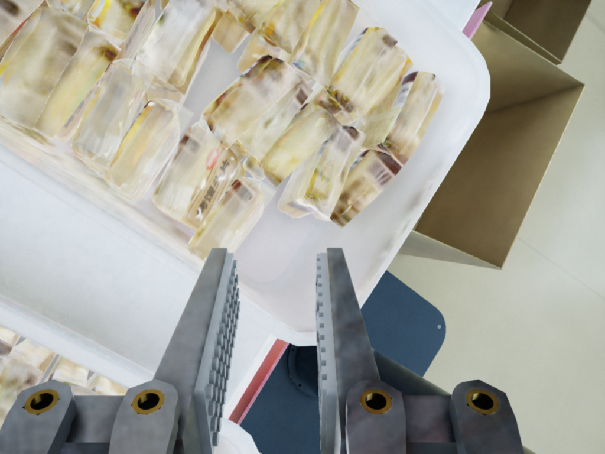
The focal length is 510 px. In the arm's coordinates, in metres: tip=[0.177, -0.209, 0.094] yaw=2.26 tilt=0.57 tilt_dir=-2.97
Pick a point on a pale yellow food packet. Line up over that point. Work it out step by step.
Pale yellow food packet: at (243, 217)
Spot straight below the gripper: (216, 253)
Gap right in the picture ≈ 0.014 m
Gap up in the picture ≈ 0.019 m
Picture right, in the arm's axes = (cos(yaw), sin(yaw)) = (cos(2.26), sin(2.26)) = (-0.636, 0.772)
Picture up, in the arm's axes = (-sin(yaw), cos(yaw)) = (-0.772, -0.636)
Move = gap right × picture right + gap up × picture up = 0.014 × (-0.636, 0.772) + 0.019 × (-0.772, -0.636) = (-0.024, -0.001) m
Target = tip + move = (0.177, -0.209) + (-0.024, -0.001) = (0.153, -0.210) m
Length of the move = √((-0.024)² + (-0.001)²) = 0.024 m
Lined up already (within 0.02 m)? 0.024 ≥ 0.02, so no
